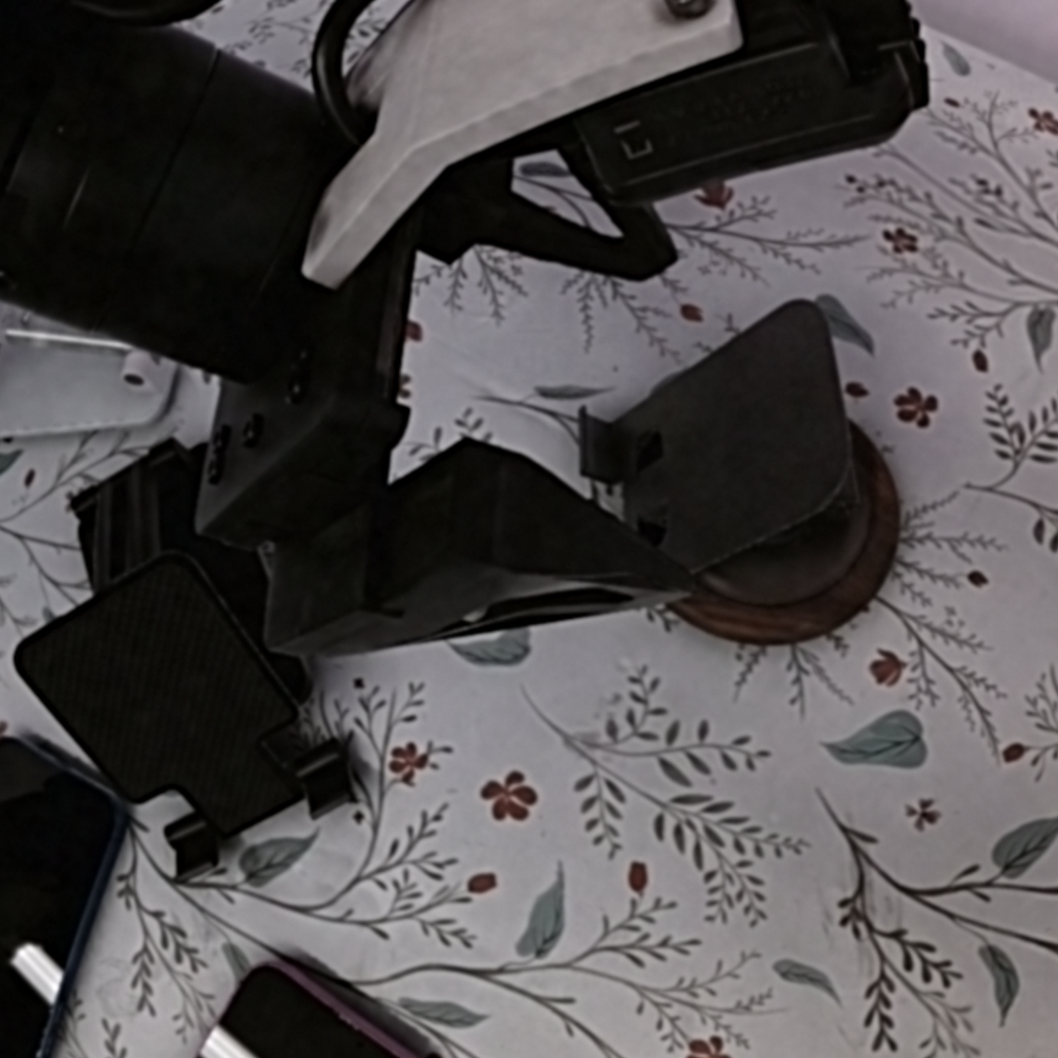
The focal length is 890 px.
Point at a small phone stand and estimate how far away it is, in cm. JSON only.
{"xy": [757, 470], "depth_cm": 24.5}
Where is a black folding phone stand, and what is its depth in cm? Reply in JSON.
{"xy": [182, 711], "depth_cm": 24.8}
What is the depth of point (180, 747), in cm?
25.3
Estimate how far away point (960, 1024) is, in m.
0.24
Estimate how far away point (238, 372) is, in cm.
14.7
